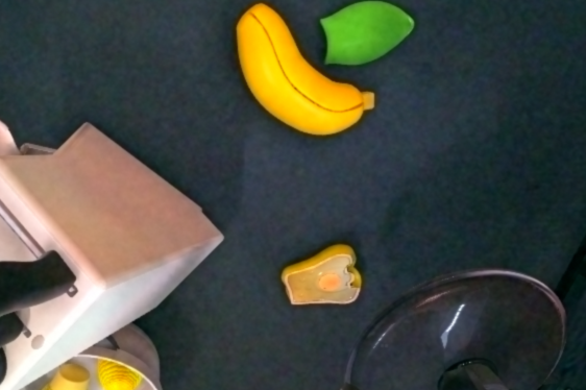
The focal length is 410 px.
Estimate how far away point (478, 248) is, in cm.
34.9
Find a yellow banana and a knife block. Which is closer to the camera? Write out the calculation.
Yellow banana: at (283, 96), depth ≈ 22.2 cm
Knife block: at (100, 239), depth ≈ 15.8 cm
Depths: 15.8 < 22.2
Answer: knife block
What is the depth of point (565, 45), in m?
0.274
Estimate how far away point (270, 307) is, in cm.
33.8
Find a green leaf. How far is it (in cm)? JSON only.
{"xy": [366, 21], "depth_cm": 23.4}
